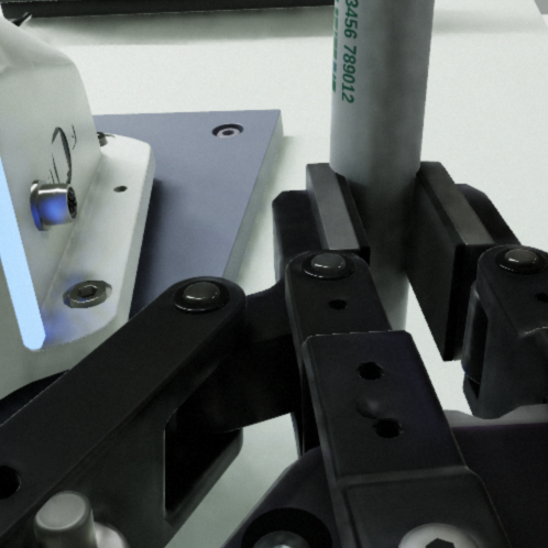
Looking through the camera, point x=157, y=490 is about 9.9 cm away.
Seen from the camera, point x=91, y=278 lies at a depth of 28.1 cm.
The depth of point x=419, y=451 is 7.5 cm.
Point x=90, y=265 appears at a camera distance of 28.9 cm.
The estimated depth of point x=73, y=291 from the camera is 27.4 cm.
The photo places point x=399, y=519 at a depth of 6.5 cm.
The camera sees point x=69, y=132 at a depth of 31.7 cm.
